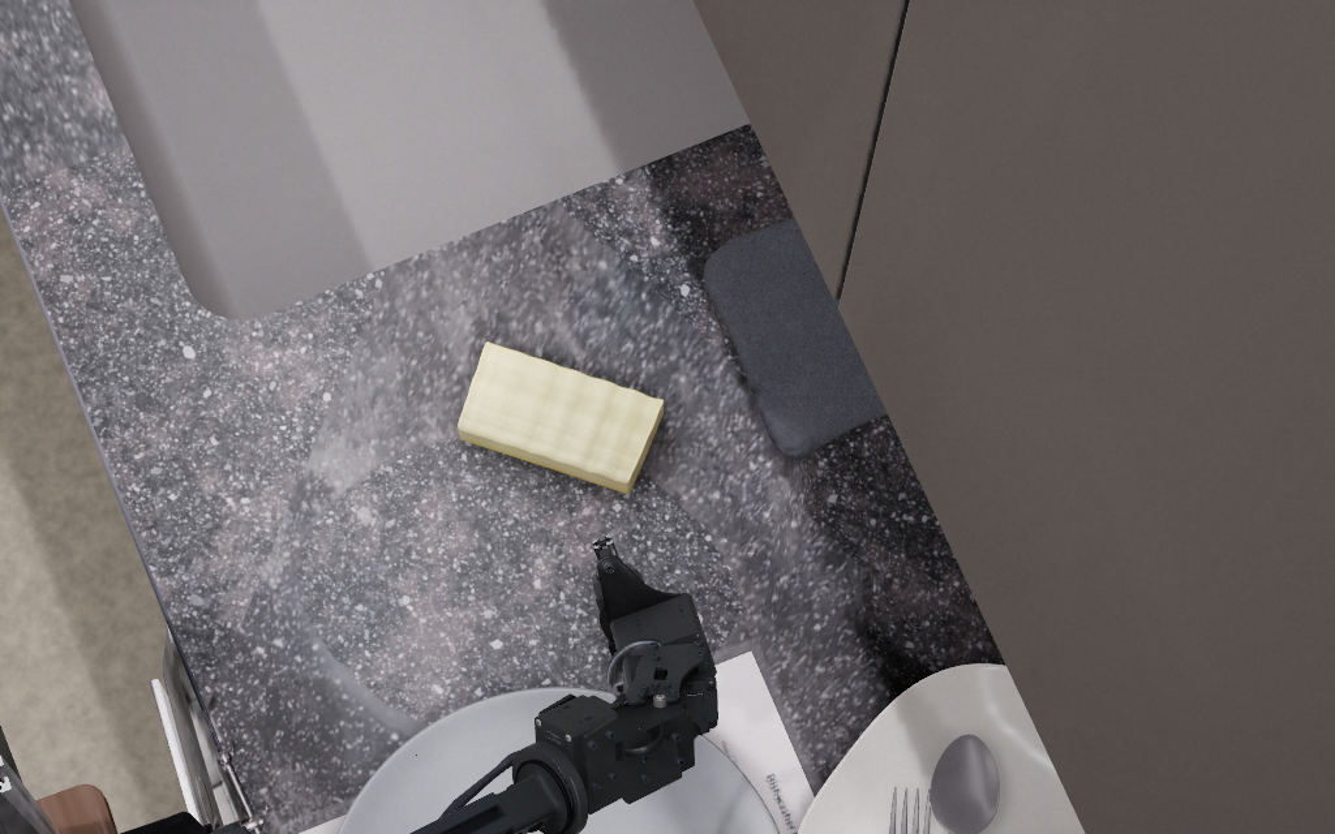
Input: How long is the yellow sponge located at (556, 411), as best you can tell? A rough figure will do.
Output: about 0.1 metres
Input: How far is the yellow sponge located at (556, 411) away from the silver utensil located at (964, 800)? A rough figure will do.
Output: about 0.3 metres
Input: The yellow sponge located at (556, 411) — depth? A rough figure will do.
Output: about 1.9 metres
